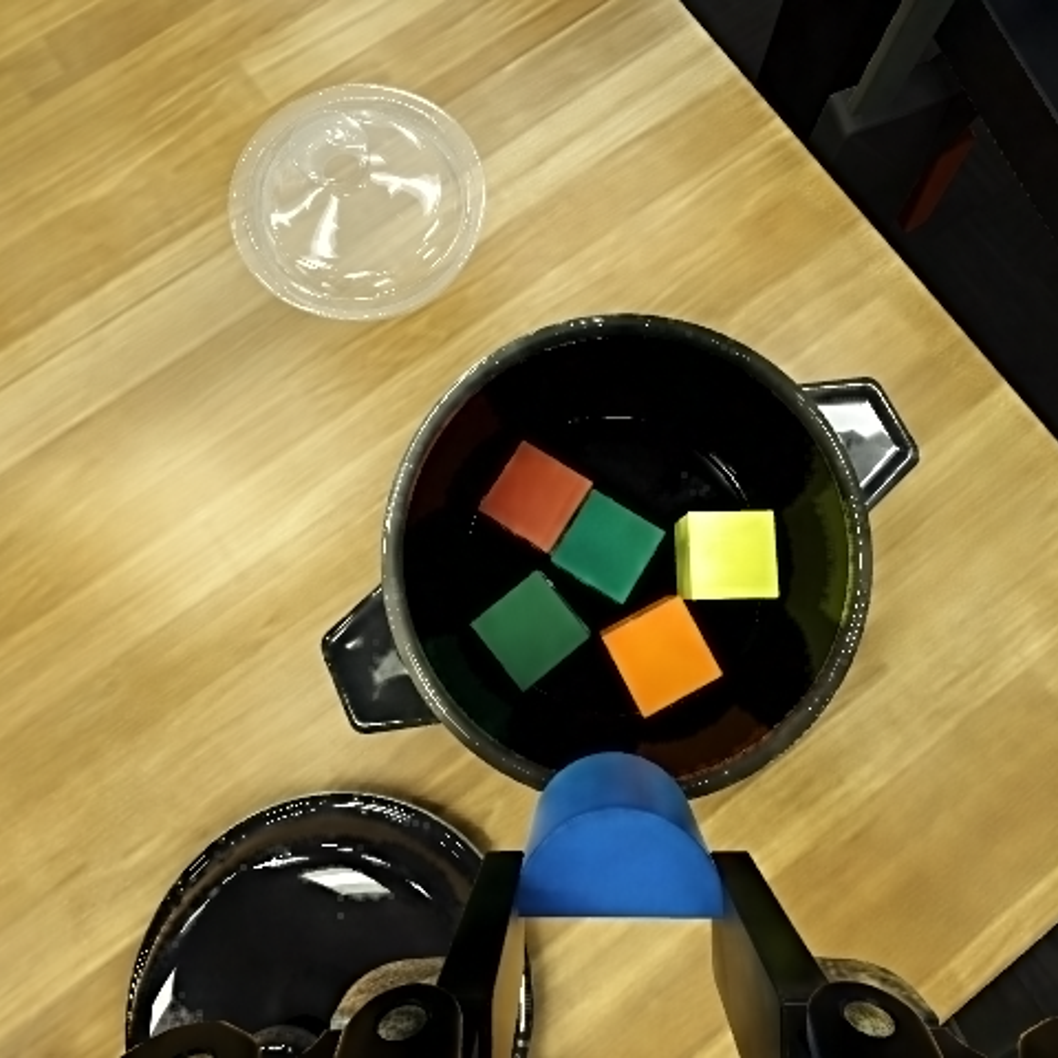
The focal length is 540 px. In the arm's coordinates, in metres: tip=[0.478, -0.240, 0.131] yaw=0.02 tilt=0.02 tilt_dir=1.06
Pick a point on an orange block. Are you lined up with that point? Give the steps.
Orange block: at (655, 646)
Going straight down, the gripper lands at: (601, 763)
Error right in the picture ≈ 0.015 m
Error up in the picture ≈ 0.042 m
Picture right, in the arm's axes = (cos(yaw), sin(yaw)) = (cos(0.02), sin(0.02)) = (1.000, 0.020)
Picture up, in the arm's axes = (-sin(yaw), cos(yaw)) = (-0.020, 1.000)
Move = error right × picture right + error up × picture up = 0.015 × (1.000, 0.020) + 0.042 × (-0.020, 1.000) = (0.014, 0.042) m
New position = tip + move = (0.478, -0.240) + (0.014, 0.042) = (0.492, -0.198) m
Distance to move = √(0.014² + 0.042²) = 0.044 m
Lined up (within 0.02 m)? 0.044 ≥ 0.02, so no
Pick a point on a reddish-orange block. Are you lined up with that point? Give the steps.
Reddish-orange block: at (536, 501)
Going straight down, the gripper lands at: (601, 763)
Error right in the picture ≈ -0.020 m
Error up in the picture ≈ 0.084 m
Picture right, in the arm's axes = (cos(yaw), sin(yaw)) = (cos(0.02), sin(0.02)) = (1.000, 0.020)
Picture up, in the arm's axes = (-sin(yaw), cos(yaw)) = (-0.020, 1.000)
Move = error right × picture right + error up × picture up = -0.020 × (1.000, 0.020) + 0.084 × (-0.020, 1.000) = (-0.022, 0.084) m
New position = tip + move = (0.478, -0.240) + (-0.022, 0.084) = (0.456, -0.156) m
Distance to move = √((-0.022)² + 0.084²) = 0.087 m
Lined up (within 0.02 m)? 0.087 ≥ 0.02, so no
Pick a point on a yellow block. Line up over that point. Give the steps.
Yellow block: at (713, 558)
Going straight down, the gripper lands at: (601, 763)
Error right in the picture ≈ 0.032 m
Error up in the picture ≈ 0.067 m
Picture right, in the arm's axes = (cos(yaw), sin(yaw)) = (cos(0.02), sin(0.02)) = (1.000, 0.020)
Picture up, in the arm's axes = (-sin(yaw), cos(yaw)) = (-0.020, 1.000)
Move = error right × picture right + error up × picture up = 0.032 × (1.000, 0.020) + 0.067 × (-0.020, 1.000) = (0.031, 0.068) m
New position = tip + move = (0.478, -0.240) + (0.031, 0.068) = (0.509, -0.172) m
Distance to move = √(0.031² + 0.068²) = 0.075 m
Lined up before moving (within 0.02 m)? 0.075 ≥ 0.02, so no
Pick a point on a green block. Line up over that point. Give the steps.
Green block: at (613, 563)
Going straight down, the gripper lands at: (601, 763)
Error right in the picture ≈ 0.002 m
Error up in the picture ≈ 0.066 m
Picture right, in the arm's axes = (cos(yaw), sin(yaw)) = (cos(0.02), sin(0.02)) = (1.000, 0.020)
Picture up, in the arm's axes = (-sin(yaw), cos(yaw)) = (-0.020, 1.000)
Move = error right × picture right + error up × picture up = 0.002 × (1.000, 0.020) + 0.066 × (-0.020, 1.000) = (0.001, 0.066) m
New position = tip + move = (0.478, -0.240) + (0.001, 0.066) = (0.479, -0.174) m
Distance to move = √(0.001² + 0.066²) = 0.066 m
Lined up before moving (within 0.02 m)? 0.066 ≥ 0.02, so no
